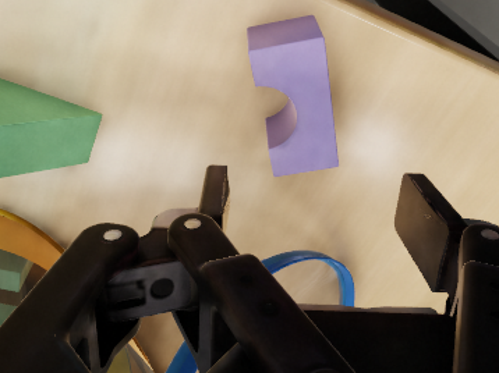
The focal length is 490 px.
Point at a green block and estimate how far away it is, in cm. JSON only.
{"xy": [27, 123], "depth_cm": 25.5}
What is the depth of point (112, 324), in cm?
11.6
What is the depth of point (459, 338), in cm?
8.3
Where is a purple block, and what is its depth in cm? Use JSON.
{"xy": [301, 61], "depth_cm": 23.4}
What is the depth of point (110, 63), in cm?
27.3
